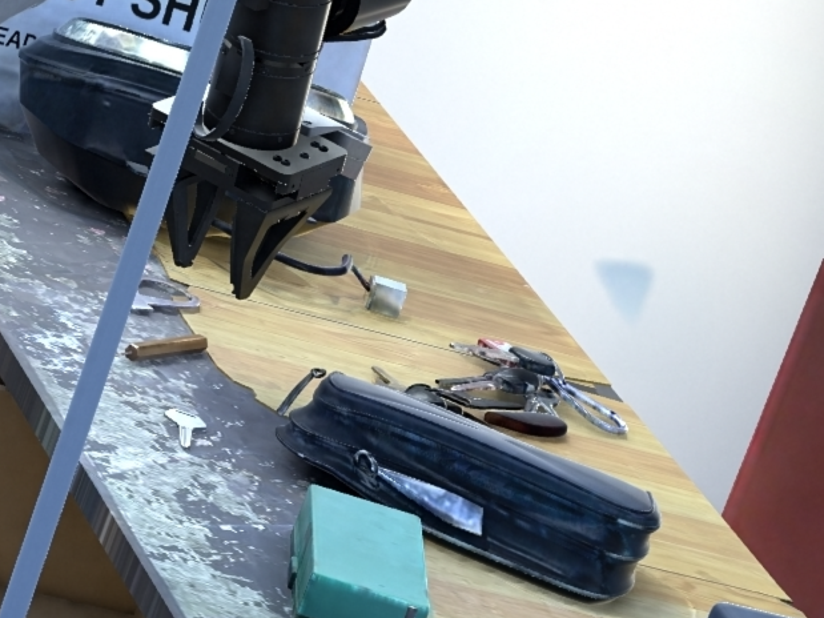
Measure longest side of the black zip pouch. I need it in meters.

0.22 meters

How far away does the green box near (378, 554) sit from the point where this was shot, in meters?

3.31 meters

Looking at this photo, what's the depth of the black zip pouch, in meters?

3.47 meters

